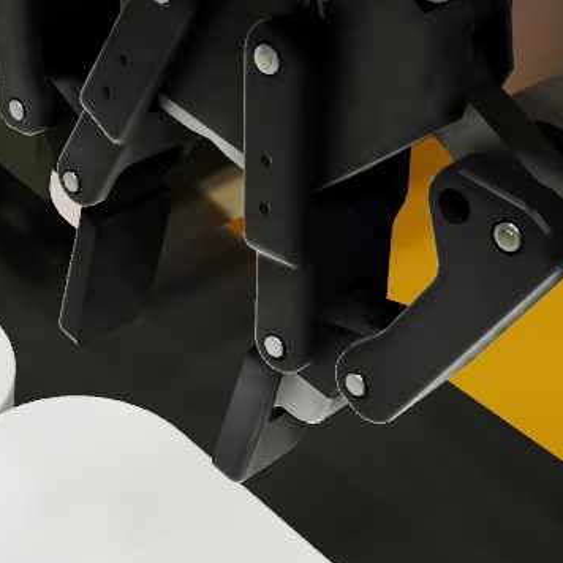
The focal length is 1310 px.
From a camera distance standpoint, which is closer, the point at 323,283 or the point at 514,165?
the point at 514,165

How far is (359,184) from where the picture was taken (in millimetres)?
242

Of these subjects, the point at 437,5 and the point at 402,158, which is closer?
the point at 437,5

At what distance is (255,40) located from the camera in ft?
0.694

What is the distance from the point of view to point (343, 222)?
23.5 cm

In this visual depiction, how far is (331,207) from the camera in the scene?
0.233 metres

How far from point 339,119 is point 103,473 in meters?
0.306

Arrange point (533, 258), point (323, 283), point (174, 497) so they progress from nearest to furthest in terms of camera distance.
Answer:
1. point (533, 258)
2. point (323, 283)
3. point (174, 497)

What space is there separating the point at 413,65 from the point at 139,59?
55 millimetres

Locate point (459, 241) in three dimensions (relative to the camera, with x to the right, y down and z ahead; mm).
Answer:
(28, -6, 204)

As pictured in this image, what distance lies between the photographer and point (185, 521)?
48.3 centimetres

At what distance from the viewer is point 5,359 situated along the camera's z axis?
1.759 feet

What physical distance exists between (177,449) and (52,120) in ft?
0.849

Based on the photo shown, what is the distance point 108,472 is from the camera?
0.495m

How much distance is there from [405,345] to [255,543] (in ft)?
0.904

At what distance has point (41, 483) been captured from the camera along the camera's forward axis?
48.6 cm

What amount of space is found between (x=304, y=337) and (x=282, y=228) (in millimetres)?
24

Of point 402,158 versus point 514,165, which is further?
point 402,158

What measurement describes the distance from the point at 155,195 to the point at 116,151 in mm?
28

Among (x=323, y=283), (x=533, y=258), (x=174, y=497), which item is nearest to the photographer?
(x=533, y=258)

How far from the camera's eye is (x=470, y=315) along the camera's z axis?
0.684 ft

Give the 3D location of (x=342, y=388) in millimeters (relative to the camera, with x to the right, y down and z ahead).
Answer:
(11, 19, 235)

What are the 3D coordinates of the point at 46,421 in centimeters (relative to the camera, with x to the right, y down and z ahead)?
(-9.1, 5.4, 51.0)
